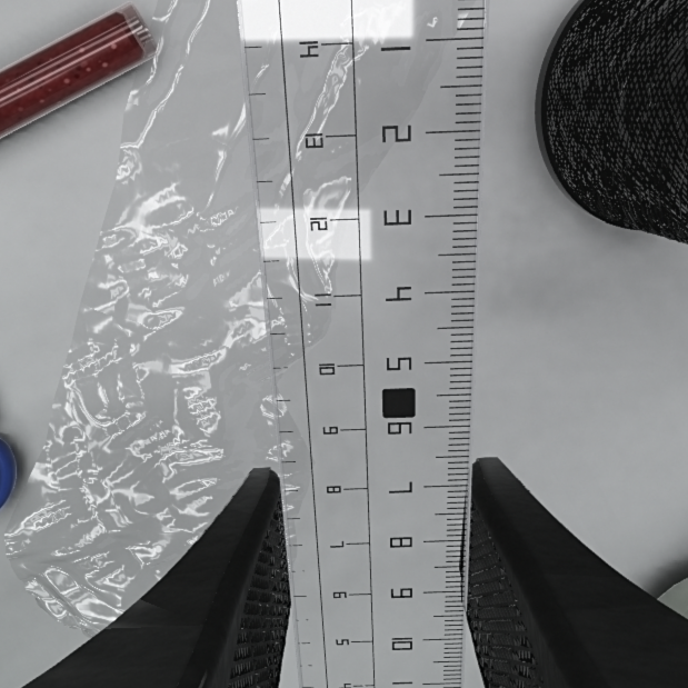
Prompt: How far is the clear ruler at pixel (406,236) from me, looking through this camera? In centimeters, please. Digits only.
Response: 8.6

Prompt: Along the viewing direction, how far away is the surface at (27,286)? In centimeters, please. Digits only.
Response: 21.2

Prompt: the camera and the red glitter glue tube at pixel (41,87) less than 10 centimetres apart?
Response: no

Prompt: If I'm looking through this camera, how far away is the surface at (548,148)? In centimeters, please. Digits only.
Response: 21.2

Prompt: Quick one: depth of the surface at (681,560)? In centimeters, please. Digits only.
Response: 27.9

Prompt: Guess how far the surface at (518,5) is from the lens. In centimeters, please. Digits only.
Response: 20.4

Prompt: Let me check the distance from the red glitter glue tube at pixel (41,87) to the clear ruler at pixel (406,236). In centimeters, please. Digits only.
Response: 14.1

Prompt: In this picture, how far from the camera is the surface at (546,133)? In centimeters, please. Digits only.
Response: 21.1

